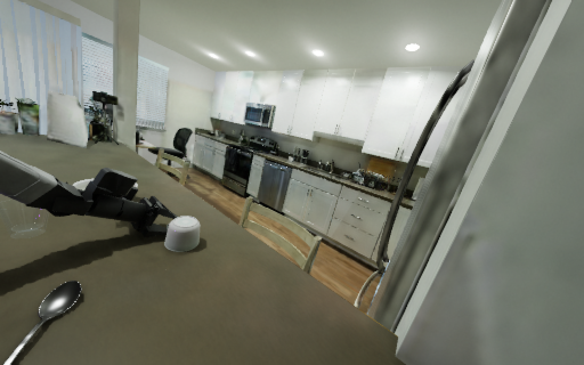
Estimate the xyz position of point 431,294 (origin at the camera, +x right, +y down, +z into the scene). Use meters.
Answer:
(0.258, 0.207, 0.329)

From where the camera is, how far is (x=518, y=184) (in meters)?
0.262

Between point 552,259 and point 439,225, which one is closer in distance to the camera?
point 552,259

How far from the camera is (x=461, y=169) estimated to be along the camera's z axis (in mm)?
404

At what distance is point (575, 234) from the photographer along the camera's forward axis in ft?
0.776

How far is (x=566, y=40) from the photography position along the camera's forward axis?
0.233m

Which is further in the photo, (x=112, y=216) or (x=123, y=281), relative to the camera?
(x=112, y=216)

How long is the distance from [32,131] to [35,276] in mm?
1594

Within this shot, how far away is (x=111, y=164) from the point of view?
103.5 centimetres

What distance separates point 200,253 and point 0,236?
0.444 meters

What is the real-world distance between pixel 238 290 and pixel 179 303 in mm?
123

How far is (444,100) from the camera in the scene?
2.150 feet

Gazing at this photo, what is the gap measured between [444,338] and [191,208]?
0.852m

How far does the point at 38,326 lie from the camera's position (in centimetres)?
27.5

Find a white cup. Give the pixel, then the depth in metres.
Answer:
(183, 238), 0.500 metres

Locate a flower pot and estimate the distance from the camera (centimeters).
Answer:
(30, 113), 117.4 centimeters

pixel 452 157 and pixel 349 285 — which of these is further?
pixel 349 285

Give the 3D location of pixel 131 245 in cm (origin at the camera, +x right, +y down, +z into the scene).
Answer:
(-44.1, 17.4, 49.1)

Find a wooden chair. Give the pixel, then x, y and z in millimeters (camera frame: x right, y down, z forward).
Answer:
[292, 249], at (3, 311, 832)

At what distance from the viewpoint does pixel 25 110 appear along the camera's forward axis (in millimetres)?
1158
